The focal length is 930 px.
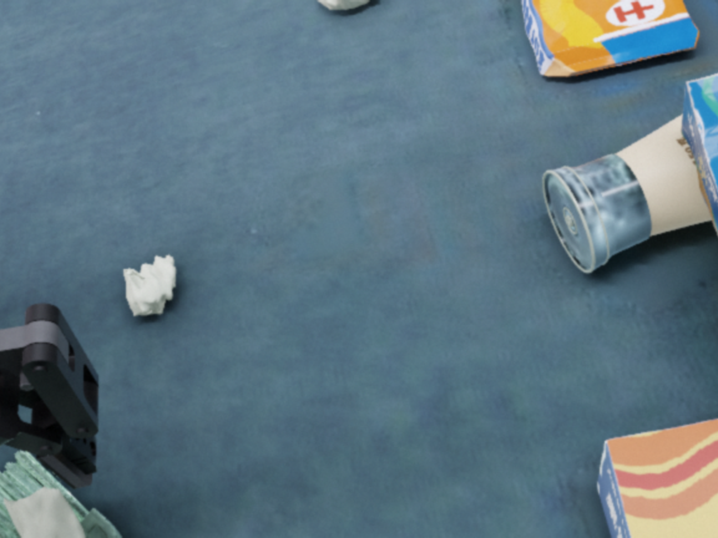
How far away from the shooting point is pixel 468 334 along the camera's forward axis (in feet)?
1.609

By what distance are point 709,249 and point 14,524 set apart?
15.05 inches

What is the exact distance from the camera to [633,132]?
544 mm

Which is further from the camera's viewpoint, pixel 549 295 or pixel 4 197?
pixel 4 197

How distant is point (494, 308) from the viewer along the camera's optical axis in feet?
1.628

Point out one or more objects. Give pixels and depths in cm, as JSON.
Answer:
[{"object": "small white paper scrap", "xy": [155, 292], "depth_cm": 52.7}, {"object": "cream bottle", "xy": [647, 157], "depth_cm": 46.6}]

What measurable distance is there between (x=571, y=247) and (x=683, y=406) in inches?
4.19

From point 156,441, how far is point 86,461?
4.03 inches

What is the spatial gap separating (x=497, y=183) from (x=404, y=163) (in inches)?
2.39

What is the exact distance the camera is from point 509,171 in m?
0.547

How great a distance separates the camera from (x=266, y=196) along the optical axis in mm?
576

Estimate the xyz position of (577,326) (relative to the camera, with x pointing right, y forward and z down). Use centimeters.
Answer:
(11.4, 47.9, 3.0)

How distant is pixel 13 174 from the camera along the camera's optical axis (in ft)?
2.083

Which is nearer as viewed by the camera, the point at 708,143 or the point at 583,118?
the point at 708,143

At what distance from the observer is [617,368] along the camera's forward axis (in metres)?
0.461

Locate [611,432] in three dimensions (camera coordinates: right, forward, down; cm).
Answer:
(12.2, 44.3, 7.9)

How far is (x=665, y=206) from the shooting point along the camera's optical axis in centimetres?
46.4
